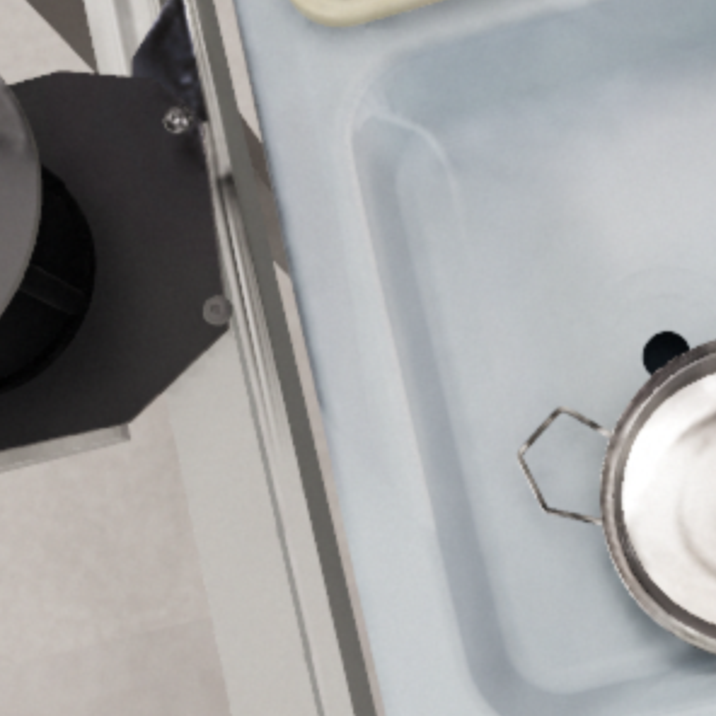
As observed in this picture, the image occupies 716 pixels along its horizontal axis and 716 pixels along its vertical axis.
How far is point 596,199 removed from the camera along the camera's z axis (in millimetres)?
378

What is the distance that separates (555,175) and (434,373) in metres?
0.082

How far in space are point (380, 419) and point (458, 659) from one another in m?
0.072

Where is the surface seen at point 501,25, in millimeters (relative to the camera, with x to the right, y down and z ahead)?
(44, -100, 337)

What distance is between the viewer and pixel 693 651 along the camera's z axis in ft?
1.140

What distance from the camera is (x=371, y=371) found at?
32.8cm

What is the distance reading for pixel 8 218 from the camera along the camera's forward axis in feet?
1.074

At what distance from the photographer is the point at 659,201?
373 mm

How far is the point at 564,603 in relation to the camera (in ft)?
1.180

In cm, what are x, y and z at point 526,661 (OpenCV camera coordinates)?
(5.5, 9.9, 35.8)

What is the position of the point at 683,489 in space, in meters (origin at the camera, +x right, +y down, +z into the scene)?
(0.104, 0.042, 0.347)

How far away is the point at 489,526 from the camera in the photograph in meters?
0.368

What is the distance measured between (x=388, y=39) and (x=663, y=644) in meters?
0.210

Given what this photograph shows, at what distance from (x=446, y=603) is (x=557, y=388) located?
0.093 metres

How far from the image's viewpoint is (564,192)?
1.249ft

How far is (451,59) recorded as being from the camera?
0.348m

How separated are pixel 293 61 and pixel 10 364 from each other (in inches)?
5.50
